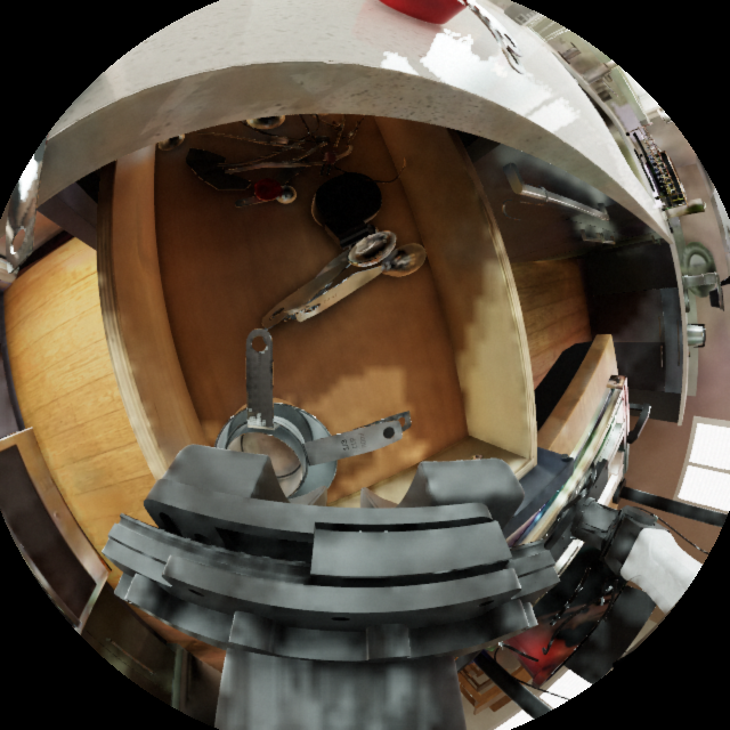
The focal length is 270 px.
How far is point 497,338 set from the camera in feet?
0.668

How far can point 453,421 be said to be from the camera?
274 millimetres

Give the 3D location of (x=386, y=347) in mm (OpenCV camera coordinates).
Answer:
(19, -16, 243)

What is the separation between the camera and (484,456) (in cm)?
23.1

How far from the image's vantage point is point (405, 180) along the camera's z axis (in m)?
0.235

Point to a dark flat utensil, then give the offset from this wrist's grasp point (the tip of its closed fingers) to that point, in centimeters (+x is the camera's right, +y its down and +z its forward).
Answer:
[212,172], offset (-12.5, -24.8, 2.5)

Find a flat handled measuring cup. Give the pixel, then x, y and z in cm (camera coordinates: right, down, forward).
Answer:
[268,441], at (-7.3, 5.8, 19.0)

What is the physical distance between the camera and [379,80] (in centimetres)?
7.5

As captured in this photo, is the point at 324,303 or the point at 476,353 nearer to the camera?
the point at 324,303

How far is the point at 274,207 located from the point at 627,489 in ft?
3.103

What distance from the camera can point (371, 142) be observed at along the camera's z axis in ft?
0.747

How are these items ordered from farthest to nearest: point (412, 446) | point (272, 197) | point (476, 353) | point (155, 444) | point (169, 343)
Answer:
1. point (412, 446)
2. point (476, 353)
3. point (272, 197)
4. point (169, 343)
5. point (155, 444)

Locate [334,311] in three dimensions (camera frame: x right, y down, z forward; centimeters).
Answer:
(-2.6, -4.5, 22.5)

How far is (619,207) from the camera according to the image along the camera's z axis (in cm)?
31.8

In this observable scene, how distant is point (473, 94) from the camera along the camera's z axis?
0.086 m

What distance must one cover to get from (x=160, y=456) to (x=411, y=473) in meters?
0.212

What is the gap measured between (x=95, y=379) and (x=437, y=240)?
46.88 inches

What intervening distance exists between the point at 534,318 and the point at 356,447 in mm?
1641

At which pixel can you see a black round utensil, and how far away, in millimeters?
[353,196], 206 millimeters

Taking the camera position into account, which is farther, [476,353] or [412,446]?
[412,446]
